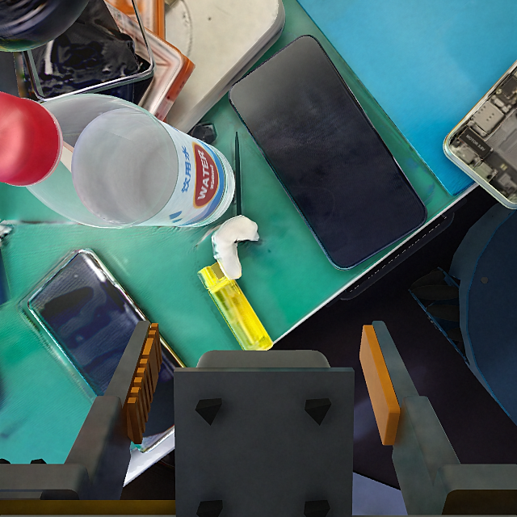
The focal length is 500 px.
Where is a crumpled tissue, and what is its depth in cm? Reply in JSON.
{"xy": [220, 248], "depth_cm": 36.7}
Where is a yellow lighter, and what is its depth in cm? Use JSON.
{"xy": [241, 325], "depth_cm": 38.3}
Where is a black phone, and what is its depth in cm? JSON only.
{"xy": [298, 87], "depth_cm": 36.4}
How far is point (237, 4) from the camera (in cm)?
35.9
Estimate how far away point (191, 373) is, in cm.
7.5
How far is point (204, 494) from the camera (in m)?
0.077
